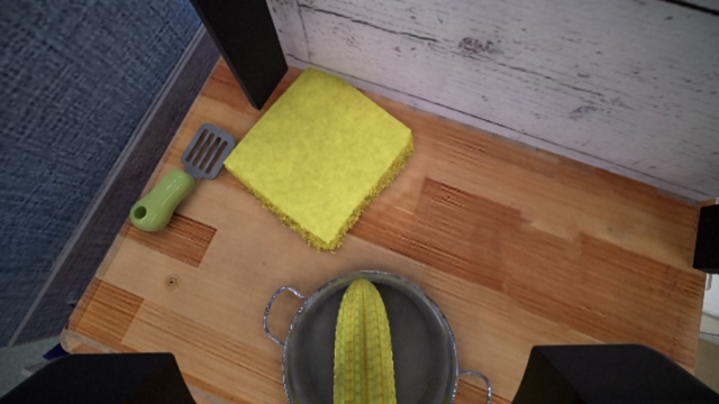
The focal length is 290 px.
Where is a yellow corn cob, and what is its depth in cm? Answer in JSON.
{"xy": [363, 330], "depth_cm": 16.1}
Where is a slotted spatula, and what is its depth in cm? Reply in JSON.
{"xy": [170, 190], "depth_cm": 19.9}
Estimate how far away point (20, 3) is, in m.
0.142
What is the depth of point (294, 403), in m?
0.165
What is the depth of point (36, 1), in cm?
14.7
